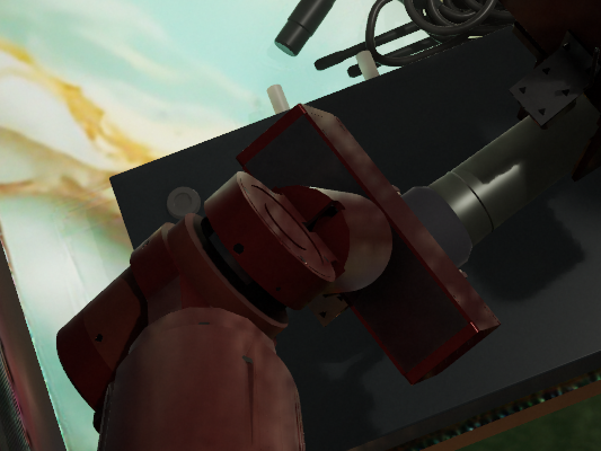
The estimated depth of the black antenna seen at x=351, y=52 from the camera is 1051 mm.
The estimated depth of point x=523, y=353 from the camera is 933 mm.
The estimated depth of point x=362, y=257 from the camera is 666 mm.
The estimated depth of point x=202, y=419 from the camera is 445 mm.
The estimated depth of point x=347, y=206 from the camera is 658 mm.
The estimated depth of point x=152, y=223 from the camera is 985 mm.
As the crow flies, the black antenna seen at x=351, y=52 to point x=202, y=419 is 634 mm.
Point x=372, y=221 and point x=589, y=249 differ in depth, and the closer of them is point x=372, y=221.
